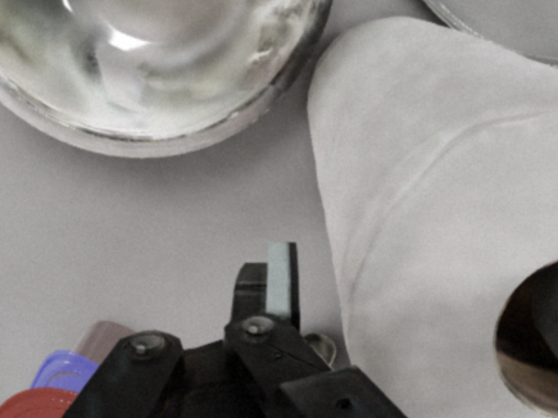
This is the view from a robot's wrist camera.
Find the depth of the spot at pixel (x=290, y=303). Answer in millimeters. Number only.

129

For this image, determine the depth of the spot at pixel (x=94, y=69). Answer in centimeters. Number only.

39.0

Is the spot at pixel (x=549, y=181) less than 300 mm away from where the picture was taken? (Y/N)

Y

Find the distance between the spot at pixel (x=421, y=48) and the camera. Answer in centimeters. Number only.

25.4

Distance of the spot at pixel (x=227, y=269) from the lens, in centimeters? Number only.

45.4

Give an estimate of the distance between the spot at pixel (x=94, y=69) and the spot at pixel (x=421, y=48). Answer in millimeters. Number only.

212

